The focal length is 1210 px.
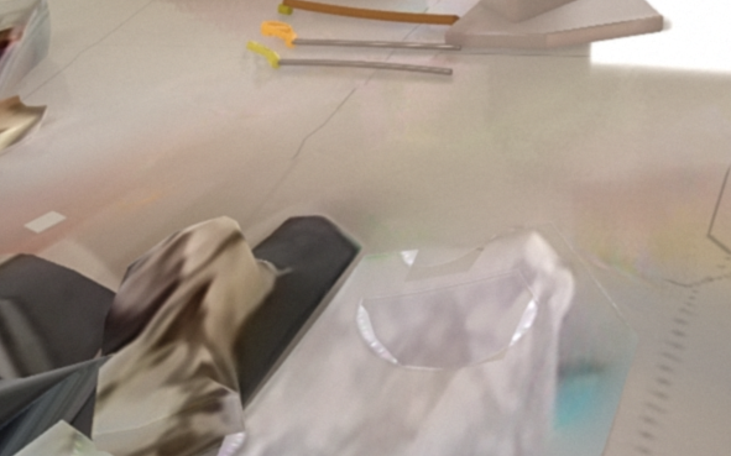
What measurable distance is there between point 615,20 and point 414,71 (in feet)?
1.409

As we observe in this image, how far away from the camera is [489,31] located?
2.617 meters

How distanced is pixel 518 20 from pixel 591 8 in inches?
6.37

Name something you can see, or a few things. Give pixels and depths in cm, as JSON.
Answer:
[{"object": "long-handled toys", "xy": [290, 35], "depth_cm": 278.6}, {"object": "brown stick", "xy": [434, 20], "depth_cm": 275.9}]

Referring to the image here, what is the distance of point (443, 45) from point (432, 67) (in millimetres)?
131

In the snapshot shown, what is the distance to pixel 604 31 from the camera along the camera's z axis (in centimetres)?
257.3

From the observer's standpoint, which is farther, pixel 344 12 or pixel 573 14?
pixel 344 12

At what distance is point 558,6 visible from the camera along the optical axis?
2.686 metres

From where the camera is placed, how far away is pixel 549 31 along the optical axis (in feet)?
8.444

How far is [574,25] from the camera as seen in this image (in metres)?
2.586

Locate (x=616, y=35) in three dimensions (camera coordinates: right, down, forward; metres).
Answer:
(0.520, -0.402, 2.579)

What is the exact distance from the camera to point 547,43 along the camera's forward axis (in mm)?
2575

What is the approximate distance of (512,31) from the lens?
8.530 ft

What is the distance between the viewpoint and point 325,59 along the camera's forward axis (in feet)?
8.650

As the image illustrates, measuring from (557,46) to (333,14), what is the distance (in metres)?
0.589

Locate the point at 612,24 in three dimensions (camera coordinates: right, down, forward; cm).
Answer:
(51.0, -42.4, 256.9)
